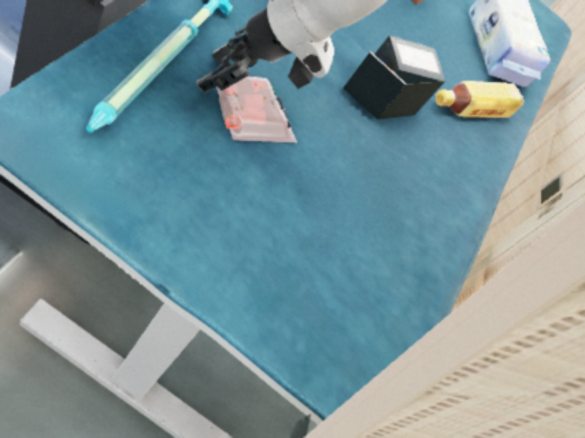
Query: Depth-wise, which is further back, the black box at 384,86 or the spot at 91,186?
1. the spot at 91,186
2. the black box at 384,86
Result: 2. the black box at 384,86
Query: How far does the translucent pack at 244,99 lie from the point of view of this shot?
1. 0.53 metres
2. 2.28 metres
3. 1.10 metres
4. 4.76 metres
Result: 3. 1.10 metres
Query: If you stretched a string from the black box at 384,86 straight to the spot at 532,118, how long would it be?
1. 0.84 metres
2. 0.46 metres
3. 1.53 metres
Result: 2. 0.46 metres
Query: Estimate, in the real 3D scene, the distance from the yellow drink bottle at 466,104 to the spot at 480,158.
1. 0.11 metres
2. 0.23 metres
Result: 1. 0.11 metres
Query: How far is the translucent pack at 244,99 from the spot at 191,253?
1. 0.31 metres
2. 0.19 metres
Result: 1. 0.31 metres
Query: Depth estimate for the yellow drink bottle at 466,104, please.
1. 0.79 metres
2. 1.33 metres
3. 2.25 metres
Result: 2. 1.33 metres
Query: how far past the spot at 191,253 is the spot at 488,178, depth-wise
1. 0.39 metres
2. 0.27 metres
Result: 1. 0.39 metres
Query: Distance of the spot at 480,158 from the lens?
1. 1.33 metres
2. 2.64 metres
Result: 1. 1.33 metres
